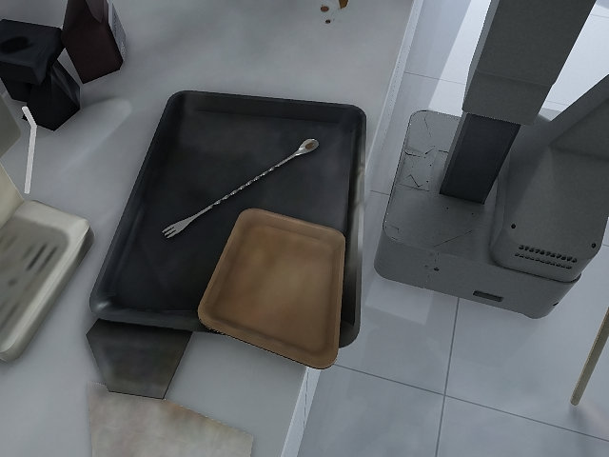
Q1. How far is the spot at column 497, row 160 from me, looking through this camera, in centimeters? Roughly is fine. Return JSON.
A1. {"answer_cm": 136}

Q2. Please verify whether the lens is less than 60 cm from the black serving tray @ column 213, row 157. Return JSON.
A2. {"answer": false}

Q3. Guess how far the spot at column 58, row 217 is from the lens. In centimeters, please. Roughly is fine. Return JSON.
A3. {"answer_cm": 72}

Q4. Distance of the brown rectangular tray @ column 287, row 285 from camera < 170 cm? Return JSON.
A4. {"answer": true}

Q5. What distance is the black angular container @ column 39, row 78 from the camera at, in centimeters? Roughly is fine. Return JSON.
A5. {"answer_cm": 80}

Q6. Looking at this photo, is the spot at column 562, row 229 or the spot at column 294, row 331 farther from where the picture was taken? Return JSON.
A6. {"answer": "spot at column 562, row 229"}

